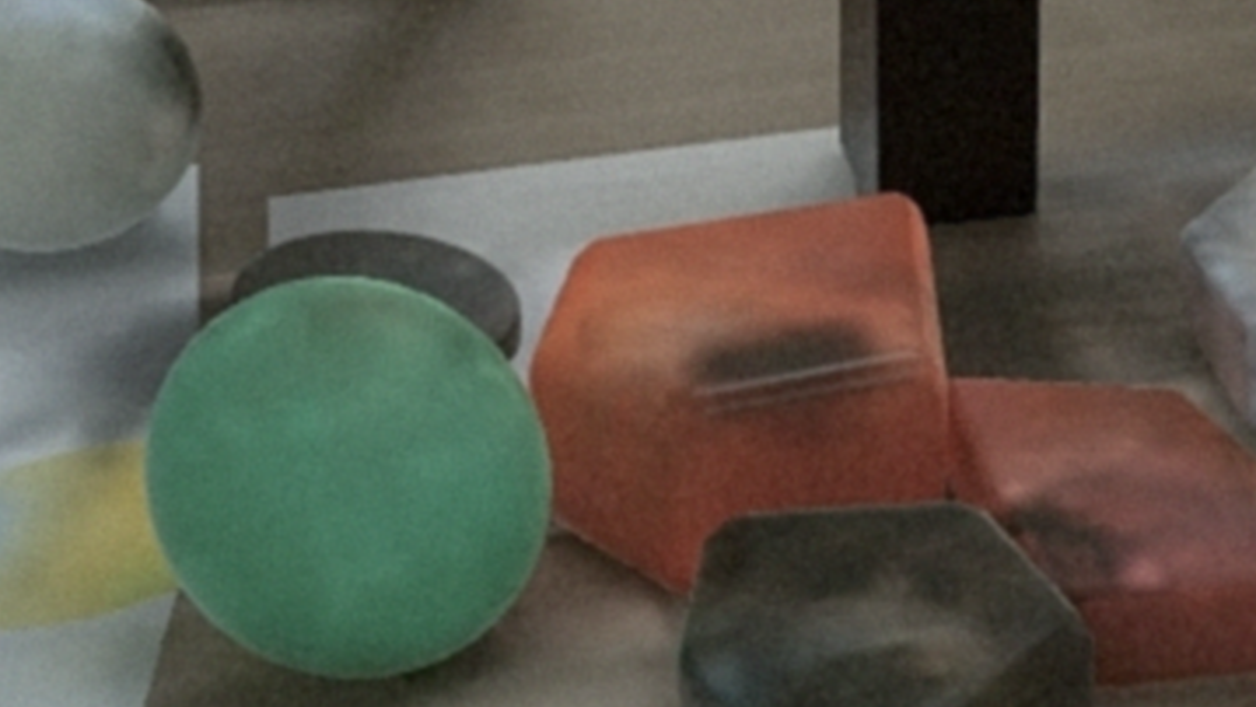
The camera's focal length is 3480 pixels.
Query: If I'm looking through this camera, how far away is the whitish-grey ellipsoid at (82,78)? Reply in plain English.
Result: 77.0 centimetres from the camera.
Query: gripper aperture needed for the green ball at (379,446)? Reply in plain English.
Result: Probably around 7.1 centimetres.
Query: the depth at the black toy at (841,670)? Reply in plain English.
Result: Looks like 55.0 centimetres.
